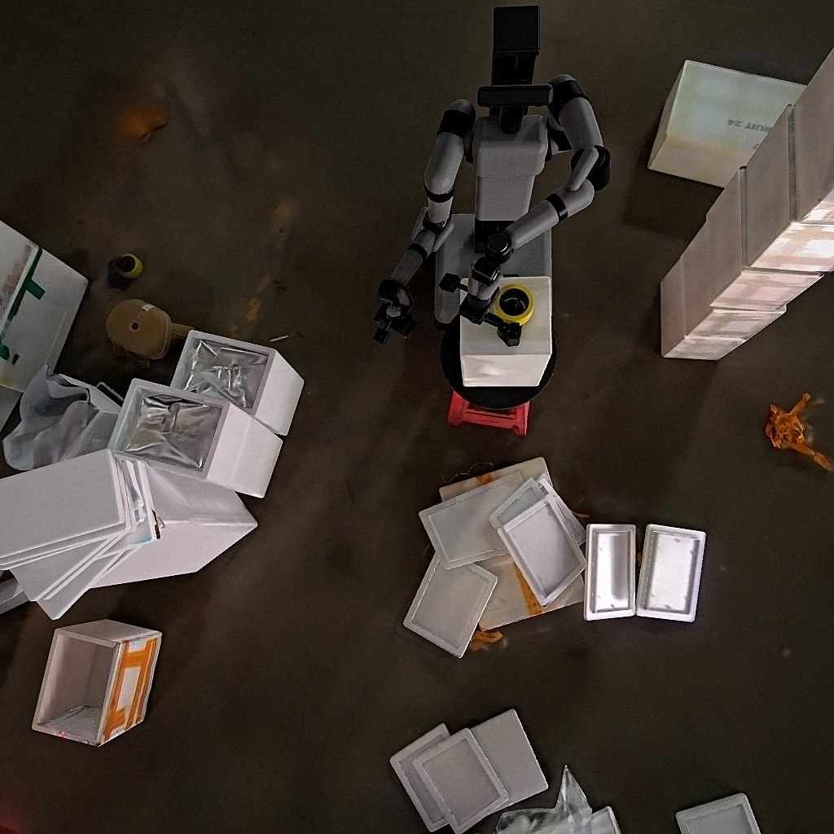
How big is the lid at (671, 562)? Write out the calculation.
Actual size ~ 34.8 cm
Opposite edges: (664, 618), (676, 527)
Size in pixels = sqrt((676 - 664)**2 + (618 - 527)**2) = 92 px
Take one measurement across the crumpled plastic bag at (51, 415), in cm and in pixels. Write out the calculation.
Actual size ~ 36.3 cm
Opposite edges: (21, 469), (70, 383)
Size in pixels = sqrt((70 - 21)**2 + (469 - 383)**2) = 99 px
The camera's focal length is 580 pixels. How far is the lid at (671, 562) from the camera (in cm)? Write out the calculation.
Depth = focal length * actual size / size in pixels = 580 * 34.8 / 92 = 219.4 cm
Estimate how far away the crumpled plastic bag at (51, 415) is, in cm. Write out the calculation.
Depth = focal length * actual size / size in pixels = 580 * 36.3 / 99 = 212.7 cm
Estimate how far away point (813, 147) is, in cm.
140.4
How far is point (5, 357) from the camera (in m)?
2.355
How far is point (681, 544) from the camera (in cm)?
226.7
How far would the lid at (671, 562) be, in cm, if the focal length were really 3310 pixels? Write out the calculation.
Depth = focal length * actual size / size in pixels = 3310 * 34.8 / 92 = 1252.0 cm
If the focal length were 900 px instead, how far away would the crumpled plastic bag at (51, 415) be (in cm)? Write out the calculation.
Depth = focal length * actual size / size in pixels = 900 * 36.3 / 99 = 330.0 cm
